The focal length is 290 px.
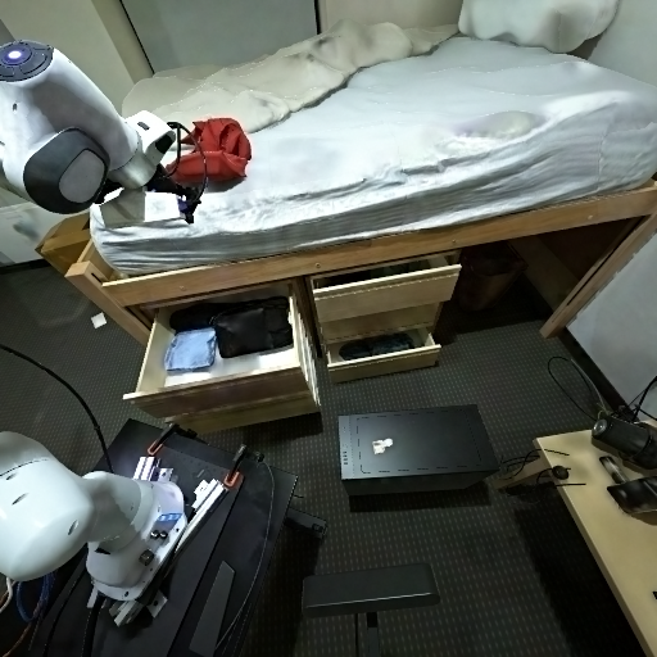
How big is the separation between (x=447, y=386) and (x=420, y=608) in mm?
973

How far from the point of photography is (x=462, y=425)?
106.4 centimetres

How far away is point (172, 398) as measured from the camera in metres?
1.02

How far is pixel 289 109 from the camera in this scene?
3.610ft

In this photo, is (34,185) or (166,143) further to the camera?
(166,143)

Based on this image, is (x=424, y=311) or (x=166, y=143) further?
(x=424, y=311)

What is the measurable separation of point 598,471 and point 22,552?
1.06m

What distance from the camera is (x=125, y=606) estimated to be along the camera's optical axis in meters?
0.60

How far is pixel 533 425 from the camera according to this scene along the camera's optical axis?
57.80 inches

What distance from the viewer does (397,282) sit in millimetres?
1192

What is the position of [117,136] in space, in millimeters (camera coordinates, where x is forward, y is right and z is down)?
(409, -301, -273)

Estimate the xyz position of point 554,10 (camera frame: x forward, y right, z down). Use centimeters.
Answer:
(116.9, 92.1, -129.2)

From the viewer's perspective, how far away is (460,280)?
6.079 ft

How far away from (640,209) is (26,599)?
219.2 cm

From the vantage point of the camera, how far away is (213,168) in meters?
0.81

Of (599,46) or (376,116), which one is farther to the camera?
(599,46)

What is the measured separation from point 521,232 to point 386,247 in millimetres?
516
